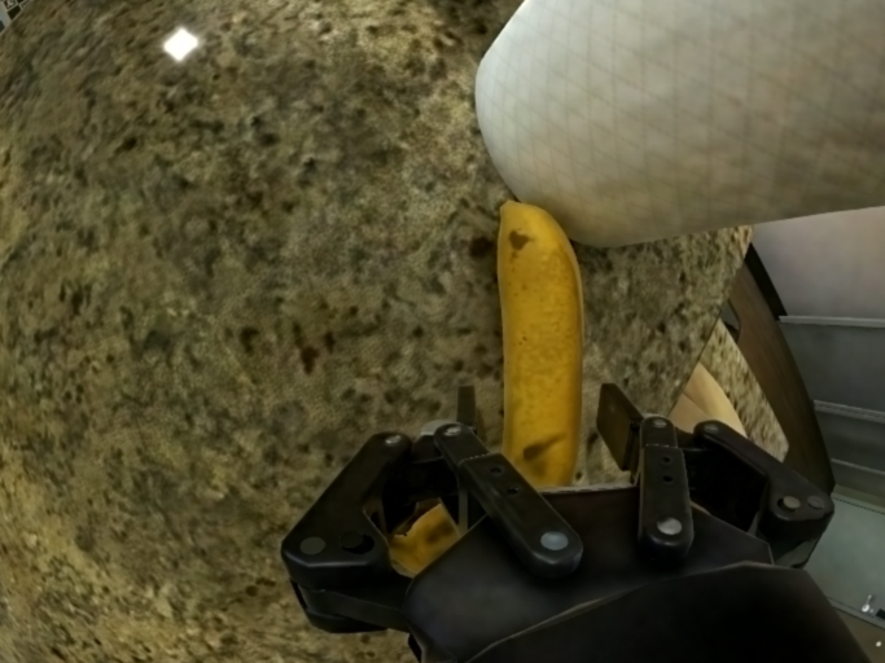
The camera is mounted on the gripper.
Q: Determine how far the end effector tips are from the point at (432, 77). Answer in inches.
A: The separation between the fingertips and the point at (432, 77) measures 6.3 in.
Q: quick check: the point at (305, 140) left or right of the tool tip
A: Horizontally, the point at (305, 140) is offset from the gripper to the left.
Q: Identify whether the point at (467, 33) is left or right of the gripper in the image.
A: The point at (467, 33) is positioned to the gripper's left.
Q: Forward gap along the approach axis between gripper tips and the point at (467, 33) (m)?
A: Looking down the gripper's axis, the fingertips are behind the point at (467, 33) by 0.052 m.
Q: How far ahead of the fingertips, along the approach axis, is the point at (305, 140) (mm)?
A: The fingertips would draw even with the point at (305, 140) after a forward move of 10 mm.
